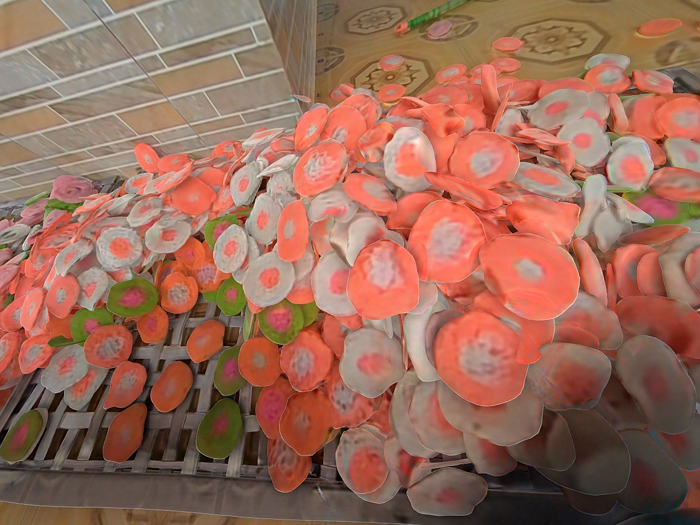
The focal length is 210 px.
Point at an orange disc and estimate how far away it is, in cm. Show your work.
Position in the image: (311, 355)
Endpoints: (290, 342), (324, 382)
Span in the image = √((324 − 290)² + (382 − 342)²) = 52 px
Actual span ≈ 6.1 cm
Distance from the camera = focal length × actual span ÷ span in the image = 210 × 6.1 ÷ 52 = 24.6 cm
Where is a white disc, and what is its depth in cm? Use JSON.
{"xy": [165, 229], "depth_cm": 33.4}
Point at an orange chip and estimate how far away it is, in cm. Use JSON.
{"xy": [120, 445], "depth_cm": 27.5}
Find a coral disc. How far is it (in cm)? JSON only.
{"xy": [671, 231], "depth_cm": 23.0}
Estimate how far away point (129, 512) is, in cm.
25.7
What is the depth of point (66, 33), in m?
0.322
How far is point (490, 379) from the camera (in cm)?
16.5
